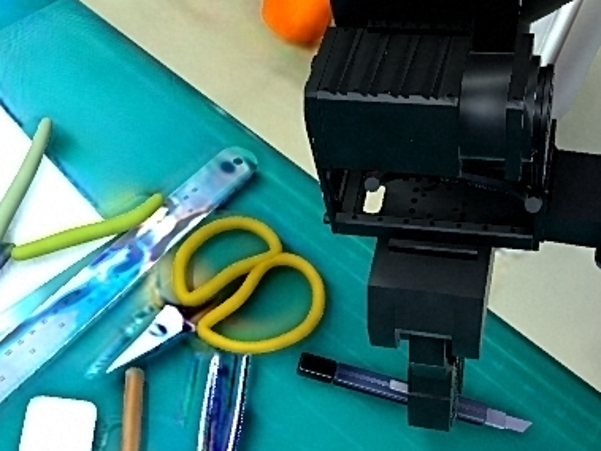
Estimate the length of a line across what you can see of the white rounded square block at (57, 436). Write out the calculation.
Actual span ≈ 4.0 cm
Opposite edges: (22, 431), (91, 441)
Span in pixels = √((91 − 22)² + (441 − 431)²) = 70 px
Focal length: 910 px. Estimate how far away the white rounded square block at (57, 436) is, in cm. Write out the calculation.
Depth = focal length × actual span / span in pixels = 910 × 4.0 / 70 = 52.0 cm
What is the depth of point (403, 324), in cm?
43.2
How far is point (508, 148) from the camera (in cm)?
35.0
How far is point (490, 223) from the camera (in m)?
0.418
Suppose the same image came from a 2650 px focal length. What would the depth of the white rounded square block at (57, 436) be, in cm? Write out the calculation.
Depth = focal length × actual span / span in pixels = 2650 × 4.0 / 70 = 151.4 cm
